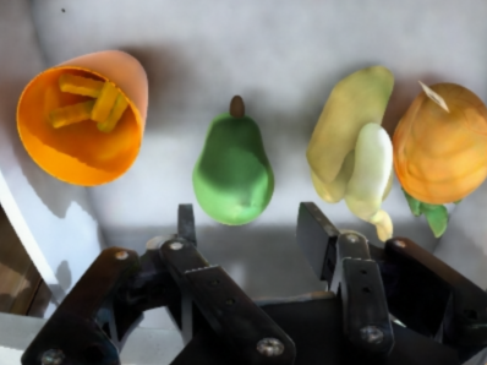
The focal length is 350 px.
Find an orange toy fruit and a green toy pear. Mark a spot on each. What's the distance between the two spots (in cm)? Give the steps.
Orange toy fruit: at (460, 141), depth ≈ 17.3 cm
Green toy pear: at (242, 184), depth ≈ 21.9 cm
Difference in the image plane ≈ 13.6 cm
Depth difference = 21.9 - 17.3 = 4.6 cm
Total distance = sqrt(difference in the image plane^2 + depth difference^2) = sqrt(13.6^2 + 4.6^2) = 14.4 cm
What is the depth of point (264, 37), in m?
0.220
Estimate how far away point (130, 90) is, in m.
0.180
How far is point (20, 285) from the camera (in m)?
0.277
